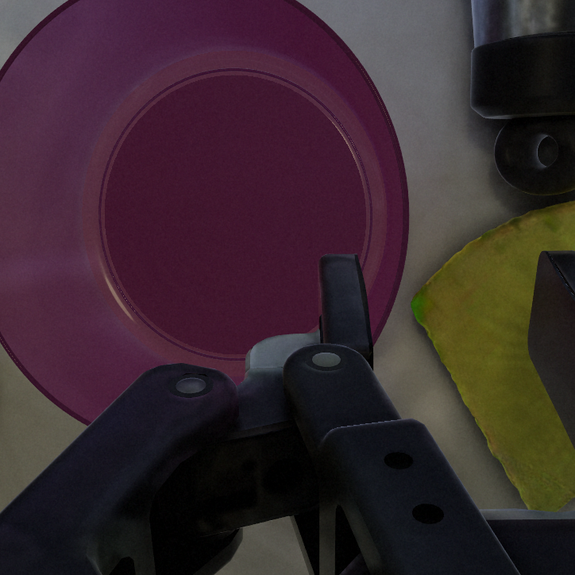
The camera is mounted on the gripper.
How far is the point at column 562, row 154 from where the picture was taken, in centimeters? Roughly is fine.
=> Around 22 centimeters.
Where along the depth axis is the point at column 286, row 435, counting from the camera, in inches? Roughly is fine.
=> Its depth is about 5 inches.
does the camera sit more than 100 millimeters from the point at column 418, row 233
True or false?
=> true
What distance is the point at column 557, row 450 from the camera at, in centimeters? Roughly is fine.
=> Depth: 23 centimeters.
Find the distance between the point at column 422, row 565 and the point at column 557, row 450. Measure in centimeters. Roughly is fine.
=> I'd say 16 centimeters.
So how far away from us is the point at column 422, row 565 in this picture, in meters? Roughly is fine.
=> 0.08 meters from the camera.
